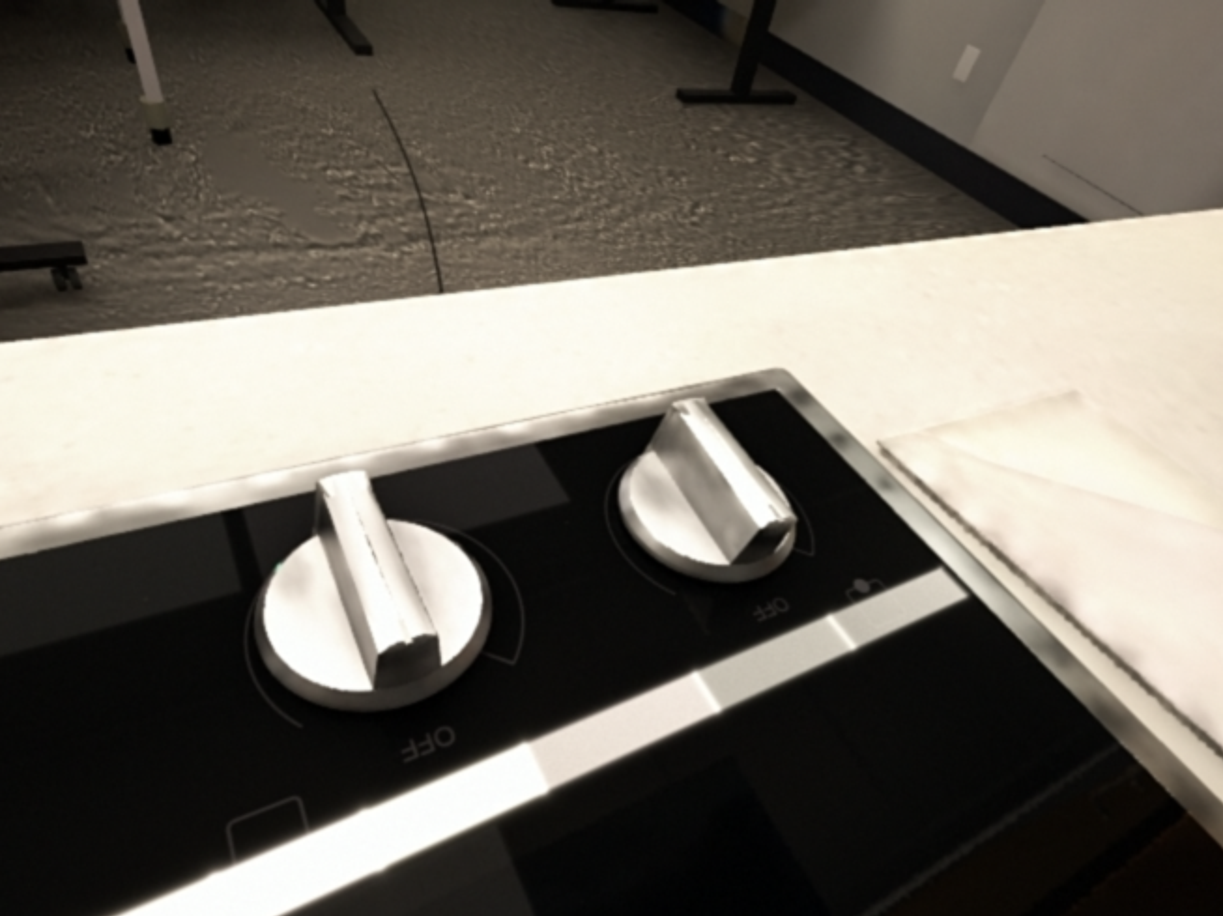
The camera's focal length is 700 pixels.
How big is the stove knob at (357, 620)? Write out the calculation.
True span ≈ 3.9 cm
Edges: (299, 695), (428, 529)
Span in pixels = √((428 − 299)² + (695 − 529)²) = 210 px
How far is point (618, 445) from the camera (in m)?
0.173
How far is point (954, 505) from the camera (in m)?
0.187
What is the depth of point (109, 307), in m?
1.523
